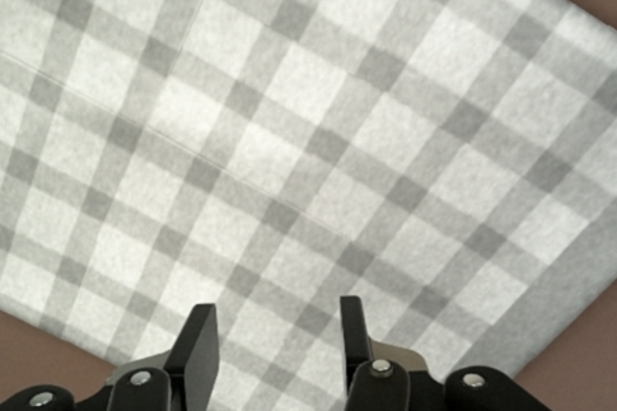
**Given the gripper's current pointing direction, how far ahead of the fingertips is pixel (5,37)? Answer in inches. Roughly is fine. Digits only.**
4

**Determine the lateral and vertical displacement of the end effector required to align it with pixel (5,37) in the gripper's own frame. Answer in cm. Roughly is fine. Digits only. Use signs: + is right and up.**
-13, 9

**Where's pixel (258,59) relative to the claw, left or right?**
left

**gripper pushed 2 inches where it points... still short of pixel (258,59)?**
yes

